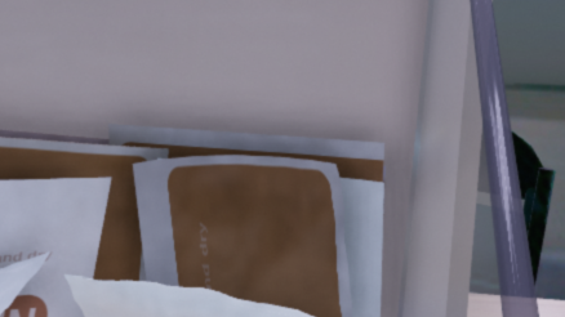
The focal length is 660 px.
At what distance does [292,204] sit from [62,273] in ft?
0.186

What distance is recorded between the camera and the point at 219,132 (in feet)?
0.519

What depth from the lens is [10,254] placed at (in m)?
0.148

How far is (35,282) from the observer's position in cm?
15.0

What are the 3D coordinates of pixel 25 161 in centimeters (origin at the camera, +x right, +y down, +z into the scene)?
(-6.1, 0.1, 15.5)

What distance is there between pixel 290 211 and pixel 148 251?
33 millimetres

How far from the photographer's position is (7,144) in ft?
0.511

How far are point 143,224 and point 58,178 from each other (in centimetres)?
2.5

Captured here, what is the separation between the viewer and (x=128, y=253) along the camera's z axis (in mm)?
156

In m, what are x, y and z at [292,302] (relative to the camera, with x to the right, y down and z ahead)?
(0.002, 0.031, 0.143)

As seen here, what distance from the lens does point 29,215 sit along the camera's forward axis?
14.9cm

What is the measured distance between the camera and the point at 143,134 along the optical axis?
15.9 centimetres

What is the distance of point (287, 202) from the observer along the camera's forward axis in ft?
0.475

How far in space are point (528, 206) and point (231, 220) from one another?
1127 mm

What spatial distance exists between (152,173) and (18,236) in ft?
0.113

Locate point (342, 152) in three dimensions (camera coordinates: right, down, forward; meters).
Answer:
(0.014, -0.001, 0.156)

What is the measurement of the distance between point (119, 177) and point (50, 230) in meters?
0.020

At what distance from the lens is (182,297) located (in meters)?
0.104
